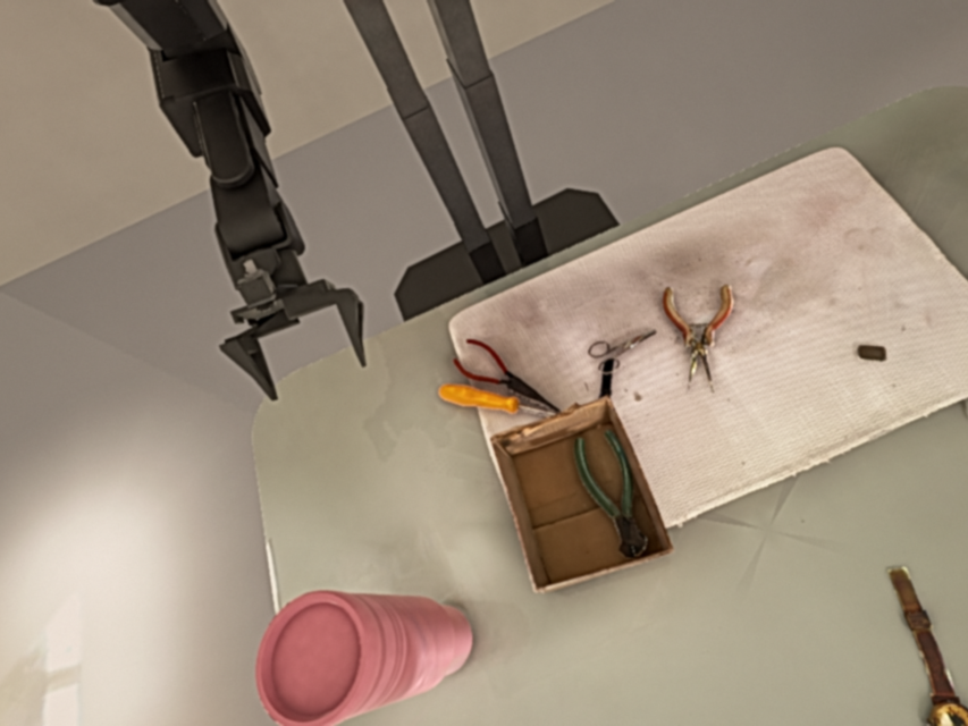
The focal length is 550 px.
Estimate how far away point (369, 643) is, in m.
0.358
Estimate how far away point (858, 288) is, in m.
0.651
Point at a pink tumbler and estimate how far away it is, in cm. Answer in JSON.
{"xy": [419, 630], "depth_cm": 43.9}
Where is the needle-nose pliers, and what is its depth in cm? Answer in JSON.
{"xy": [723, 313], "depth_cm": 65.9}
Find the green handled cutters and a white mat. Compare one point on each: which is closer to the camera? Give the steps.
Green handled cutters: at (629, 525), depth ~ 57.5 cm
White mat: at (774, 334), depth ~ 65.0 cm
Compare the depths: 57.5 < 65.0
Answer: green handled cutters
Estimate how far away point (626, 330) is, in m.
0.693
